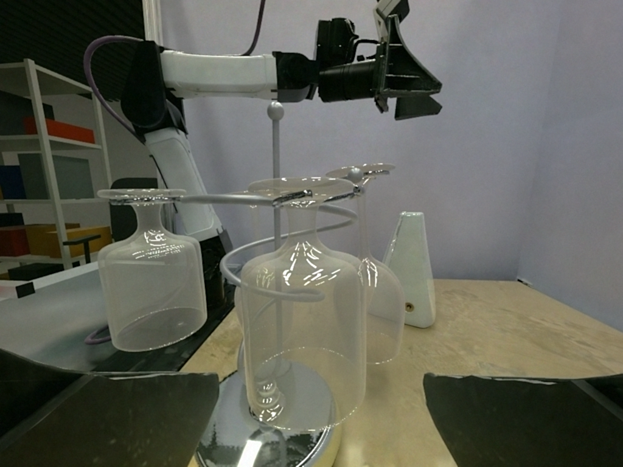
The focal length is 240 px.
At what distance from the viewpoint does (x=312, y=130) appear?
2.245ft

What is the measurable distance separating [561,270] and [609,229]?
13.5 cm

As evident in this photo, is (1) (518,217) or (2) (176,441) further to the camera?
(1) (518,217)

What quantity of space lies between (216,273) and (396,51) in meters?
0.48

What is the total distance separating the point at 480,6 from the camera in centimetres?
59.5

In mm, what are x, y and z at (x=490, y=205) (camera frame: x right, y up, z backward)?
(503, 80, -669)

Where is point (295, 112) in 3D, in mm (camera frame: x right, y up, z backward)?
(-46, 347, -681)

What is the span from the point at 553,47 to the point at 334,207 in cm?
85.7

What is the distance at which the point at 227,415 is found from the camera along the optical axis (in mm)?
234

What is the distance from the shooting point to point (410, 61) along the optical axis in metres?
0.34

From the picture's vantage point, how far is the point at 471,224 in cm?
68.2

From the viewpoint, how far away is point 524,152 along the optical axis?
63.8cm

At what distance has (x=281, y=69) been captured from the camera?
39.9cm

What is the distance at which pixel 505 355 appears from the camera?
351 millimetres

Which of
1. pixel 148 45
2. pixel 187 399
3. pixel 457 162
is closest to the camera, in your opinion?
pixel 187 399

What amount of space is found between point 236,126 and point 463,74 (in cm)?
63.3

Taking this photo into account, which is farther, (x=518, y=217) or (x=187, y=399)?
(x=518, y=217)

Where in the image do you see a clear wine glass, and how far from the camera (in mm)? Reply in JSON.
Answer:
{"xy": [299, 370], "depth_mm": 102}
